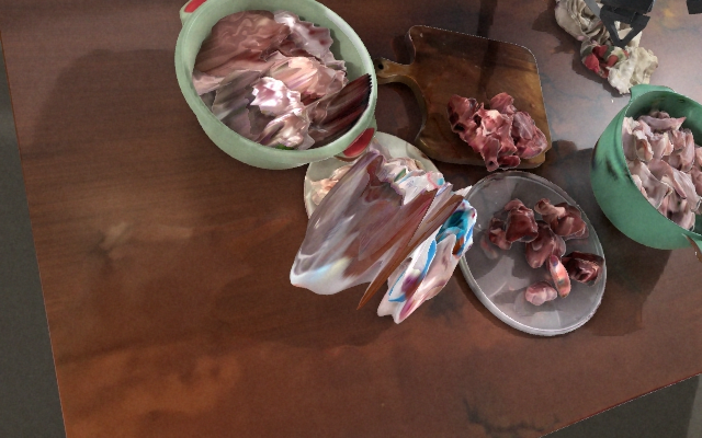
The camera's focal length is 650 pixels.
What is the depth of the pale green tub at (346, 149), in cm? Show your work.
Actual size ≈ 27.9 cm
Edge pixels: (179, 84), (377, 84)
Apparent size = 377 − 179 = 198 px
Distance = focal length × actual size ÷ apparent size = 650 × 27.9 ÷ 198 = 91.6 cm
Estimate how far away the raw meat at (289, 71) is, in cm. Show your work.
Actual size ≈ 10.9 cm
Edge pixels: (265, 59), (334, 94)
Apparent size = √((334 − 265)² + (94 − 59)²) = 77 px
Distance = focal length × actual size ÷ apparent size = 650 × 10.9 ÷ 77 = 92.0 cm
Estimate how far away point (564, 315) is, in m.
1.018
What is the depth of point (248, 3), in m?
0.938
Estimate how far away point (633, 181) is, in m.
1.006
